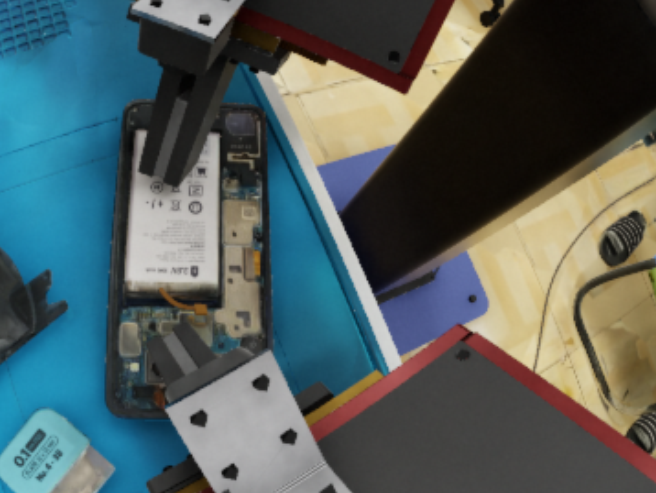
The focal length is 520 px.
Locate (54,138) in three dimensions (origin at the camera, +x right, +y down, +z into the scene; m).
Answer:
(-0.132, -0.053, 0.223)

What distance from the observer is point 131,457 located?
0.629 feet

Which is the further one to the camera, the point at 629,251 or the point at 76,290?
the point at 629,251

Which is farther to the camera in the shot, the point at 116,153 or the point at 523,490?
the point at 116,153

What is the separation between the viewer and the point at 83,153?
0.226 metres

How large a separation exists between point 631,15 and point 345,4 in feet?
1.025

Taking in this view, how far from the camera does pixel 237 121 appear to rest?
24.4cm

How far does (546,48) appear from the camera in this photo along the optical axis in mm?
426

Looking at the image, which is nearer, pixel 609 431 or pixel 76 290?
pixel 609 431

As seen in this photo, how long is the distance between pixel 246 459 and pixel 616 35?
1.360 feet

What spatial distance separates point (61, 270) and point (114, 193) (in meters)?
0.044

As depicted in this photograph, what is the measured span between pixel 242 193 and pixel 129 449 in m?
0.125

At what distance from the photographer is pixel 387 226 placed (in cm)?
80.1

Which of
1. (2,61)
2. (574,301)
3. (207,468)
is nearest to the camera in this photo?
(207,468)

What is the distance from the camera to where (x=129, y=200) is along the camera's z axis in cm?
22.2

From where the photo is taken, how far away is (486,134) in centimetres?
54.1

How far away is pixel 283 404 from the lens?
0.382 feet

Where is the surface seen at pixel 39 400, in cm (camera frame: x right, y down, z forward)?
(-11.9, 6.6, 18.7)

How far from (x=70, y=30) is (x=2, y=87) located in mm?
51

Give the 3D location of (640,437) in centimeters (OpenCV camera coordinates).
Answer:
(83.5, 48.8, 113.9)

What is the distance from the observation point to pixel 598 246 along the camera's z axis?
1284 mm

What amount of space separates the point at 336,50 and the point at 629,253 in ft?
4.548

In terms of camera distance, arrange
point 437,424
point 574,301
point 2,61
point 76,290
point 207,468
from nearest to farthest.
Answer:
point 207,468 < point 437,424 < point 76,290 < point 2,61 < point 574,301
